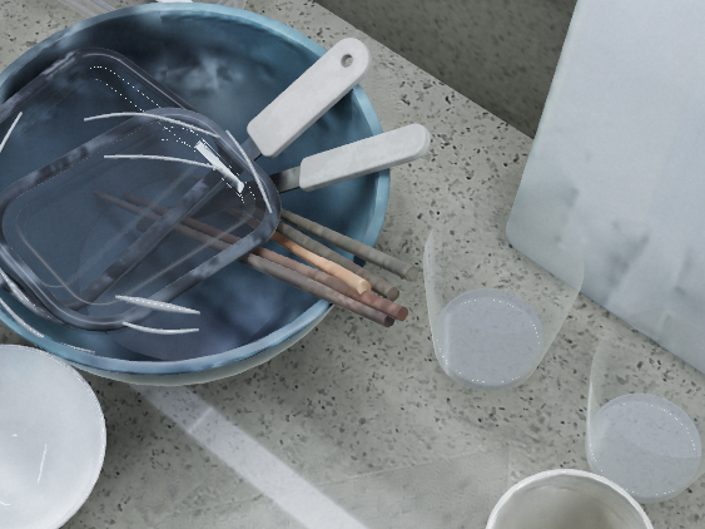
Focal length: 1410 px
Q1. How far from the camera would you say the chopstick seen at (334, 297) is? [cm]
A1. About 76.5 cm.

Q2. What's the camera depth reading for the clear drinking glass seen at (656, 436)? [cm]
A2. About 84.3 cm.

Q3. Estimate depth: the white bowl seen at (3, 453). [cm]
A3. About 83.8 cm.

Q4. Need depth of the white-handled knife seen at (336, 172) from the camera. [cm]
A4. About 82.7 cm.

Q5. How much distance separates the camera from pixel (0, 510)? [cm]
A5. About 81.9 cm.

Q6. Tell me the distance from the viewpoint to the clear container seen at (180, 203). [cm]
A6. About 82.7 cm.

